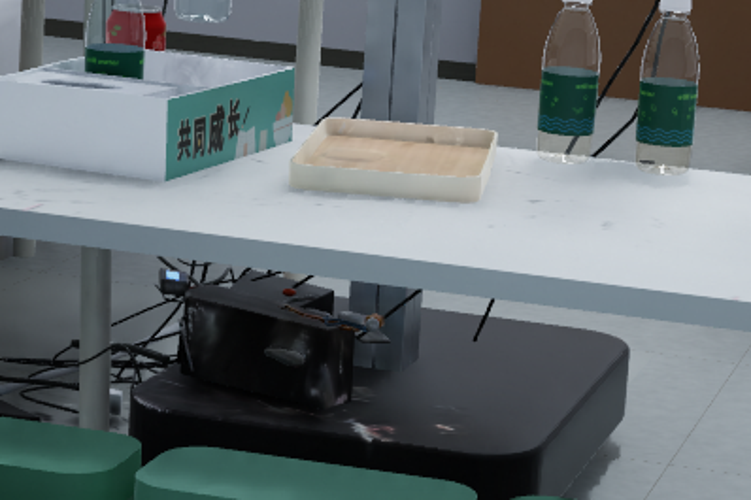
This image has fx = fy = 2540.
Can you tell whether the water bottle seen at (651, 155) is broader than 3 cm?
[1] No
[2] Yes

2

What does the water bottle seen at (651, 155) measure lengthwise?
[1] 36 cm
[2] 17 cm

2

